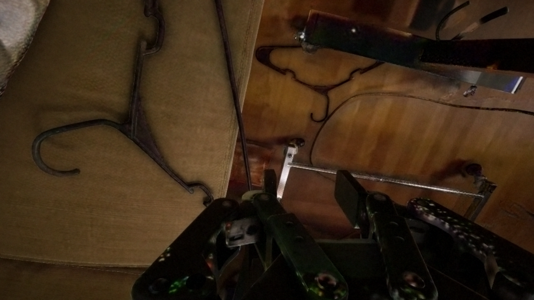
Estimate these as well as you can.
Q1. How far must the end effector move forward until its tips are level with the dark clothes hanger located at (x=133, y=126)?
A1. about 12.9 cm

Q2. Please give the horizontal and the vertical move that line up the jaws with the dark clothes hanger located at (x=133, y=126).
A2. 17.6 cm to the left / 1.2 cm up

Q3. Is the spot at (x=147, y=147) within a radius of 10 cm around the gripper fingertips?
A3. no

Q4. How far do you have to raise or lower the gripper, in its own frame, to point straight at the spot at (x=255, y=273)?
A4. 33.8 cm down

Q5. Fingertips to the spot at (x=230, y=73), what's the distance?
A5. about 17.7 cm

Q6. How far in front of the end effector tip, along its axis, is the spot at (x=255, y=273)?
A6. about 26.3 cm

